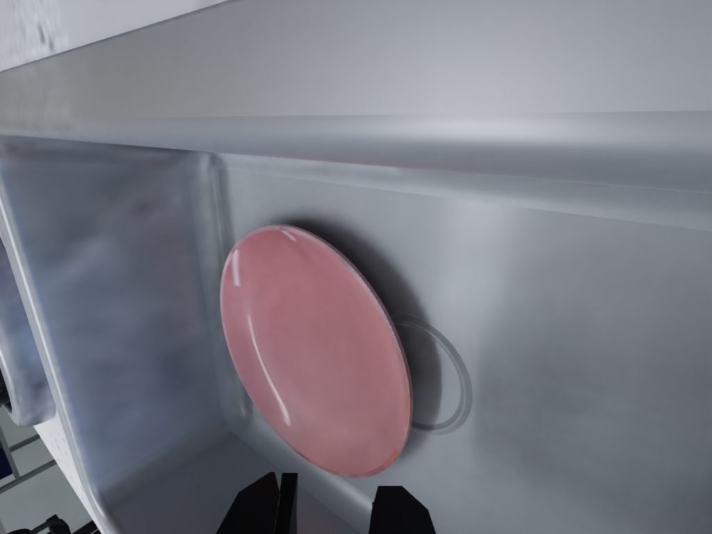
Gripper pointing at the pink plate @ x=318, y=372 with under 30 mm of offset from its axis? Yes
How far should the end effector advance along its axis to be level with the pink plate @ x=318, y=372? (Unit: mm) Around 64 mm
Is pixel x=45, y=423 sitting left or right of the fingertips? Left
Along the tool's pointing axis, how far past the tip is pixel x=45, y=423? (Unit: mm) Around 116 mm
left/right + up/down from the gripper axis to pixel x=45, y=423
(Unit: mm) Left: 174 mm, down: 80 mm
